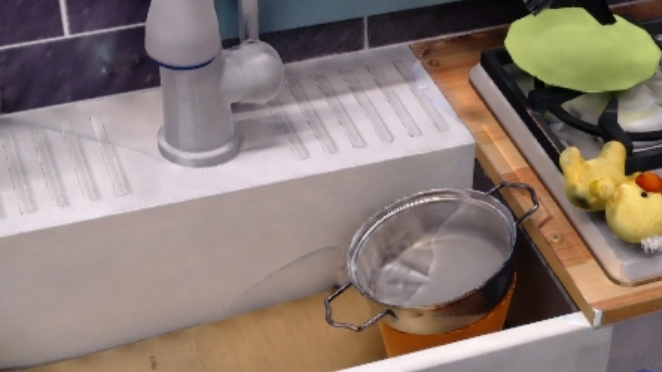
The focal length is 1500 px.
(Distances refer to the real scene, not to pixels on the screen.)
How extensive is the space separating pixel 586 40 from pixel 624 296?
20.1 cm

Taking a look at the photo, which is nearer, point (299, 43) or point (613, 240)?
point (613, 240)

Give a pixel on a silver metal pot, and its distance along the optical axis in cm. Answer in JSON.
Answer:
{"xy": [397, 256], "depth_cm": 88.8}

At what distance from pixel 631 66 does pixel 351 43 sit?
18.4cm

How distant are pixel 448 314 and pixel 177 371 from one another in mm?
177

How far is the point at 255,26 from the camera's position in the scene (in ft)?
2.901

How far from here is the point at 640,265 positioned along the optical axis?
804 mm

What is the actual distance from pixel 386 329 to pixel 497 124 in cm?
15.7

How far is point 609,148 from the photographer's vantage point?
33.07 inches

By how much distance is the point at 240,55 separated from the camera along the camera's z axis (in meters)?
0.877

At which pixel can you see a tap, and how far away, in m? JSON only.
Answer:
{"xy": [259, 61], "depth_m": 0.876}

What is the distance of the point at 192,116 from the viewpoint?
87.3cm

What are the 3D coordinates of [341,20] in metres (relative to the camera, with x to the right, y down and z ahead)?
(0.007, -0.103, 0.931)

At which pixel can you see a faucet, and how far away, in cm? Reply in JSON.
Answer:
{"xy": [173, 40], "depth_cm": 71.1}

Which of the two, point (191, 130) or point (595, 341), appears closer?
point (595, 341)

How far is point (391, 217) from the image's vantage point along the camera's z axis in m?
0.880

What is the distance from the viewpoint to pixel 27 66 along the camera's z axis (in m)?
0.913

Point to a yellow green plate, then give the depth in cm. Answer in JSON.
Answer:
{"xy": [574, 63], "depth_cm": 91.2}

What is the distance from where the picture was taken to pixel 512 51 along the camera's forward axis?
917 millimetres

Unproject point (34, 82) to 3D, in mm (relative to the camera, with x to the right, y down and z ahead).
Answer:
(-181, -63, 921)

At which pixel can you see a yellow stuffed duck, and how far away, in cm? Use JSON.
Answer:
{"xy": [600, 179], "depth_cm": 80.9}
